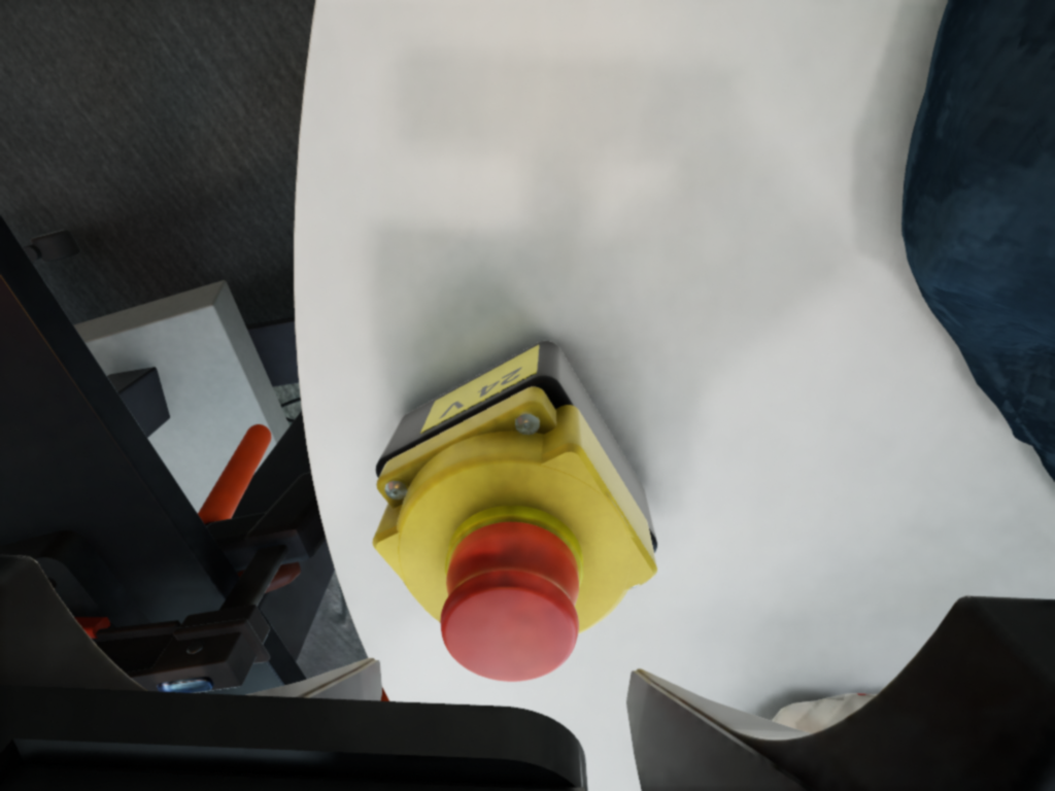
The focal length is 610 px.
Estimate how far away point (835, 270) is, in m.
0.203
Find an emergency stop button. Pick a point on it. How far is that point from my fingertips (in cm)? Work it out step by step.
Where the fingertips would meet: pixel (505, 679), depth ≈ 14.6 cm
Emergency stop button: pixel (477, 525), depth ≈ 17.2 cm
Forward = object depth - fingertip depth = 17.2 - 14.6 = 2.6 cm
Right of the fingertips ≈ -0.9 cm
Down from the fingertips ≈ -3.1 cm
Straight-line distance = √(forward² + right² + down²) = √(2.6² + (-0.9)² + (-3.1)²) = 4.1 cm
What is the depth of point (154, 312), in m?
0.926
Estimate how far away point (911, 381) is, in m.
0.220
